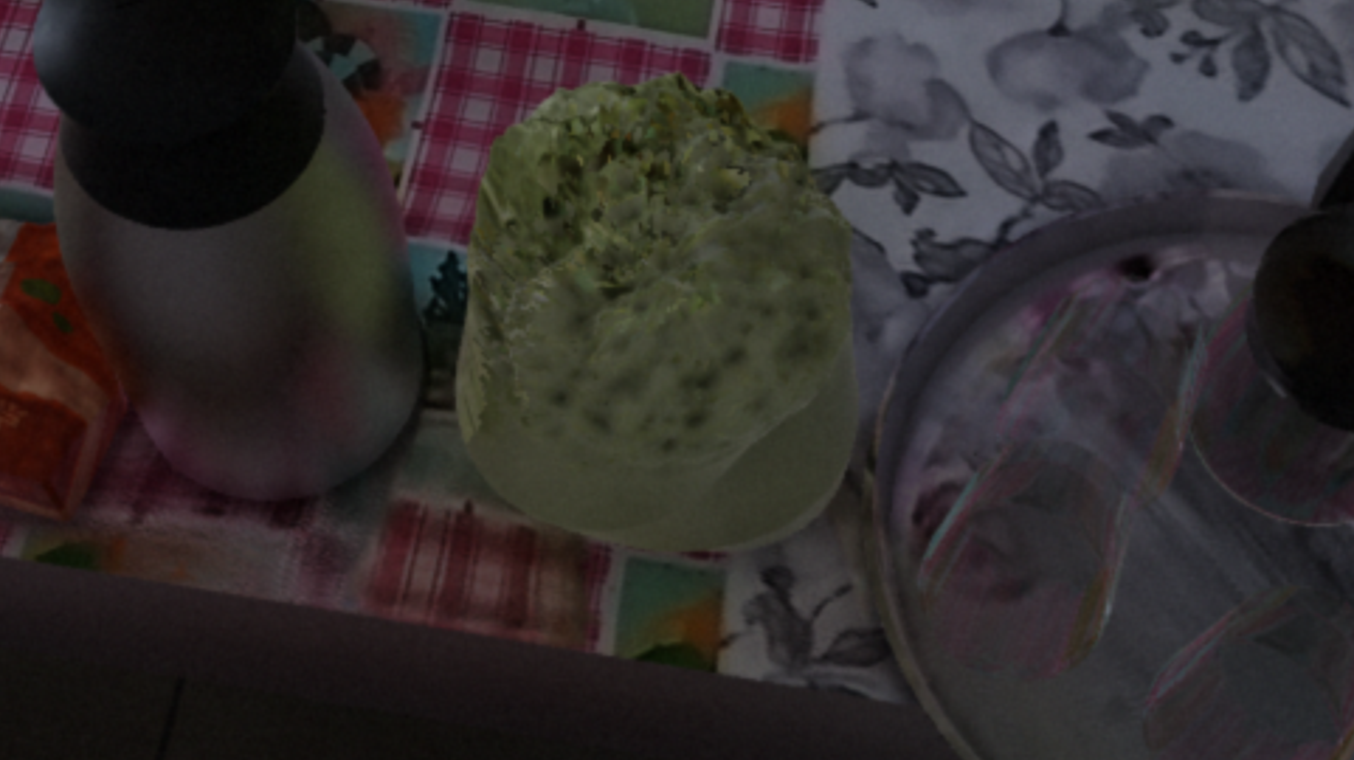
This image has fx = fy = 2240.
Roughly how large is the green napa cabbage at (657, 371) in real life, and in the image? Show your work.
Physical size ≈ 18.0 cm
Endpoints: (657, 78), (657, 551)
Size in pixels = 551 - 78 = 473 px
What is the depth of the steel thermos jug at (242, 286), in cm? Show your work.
Physical size ≈ 12.2 cm
Endpoints: (93, 333), (405, 236)
Size in pixels = sqrt((405 - 93)^2 + (333 - 236)^2) = 327 px
Depth = focal length * physical size / size in pixels = 2240 * 12.2 / 327 = 83.6 cm
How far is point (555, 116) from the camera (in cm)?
79.3
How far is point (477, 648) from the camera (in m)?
0.937
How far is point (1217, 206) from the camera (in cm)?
97.5
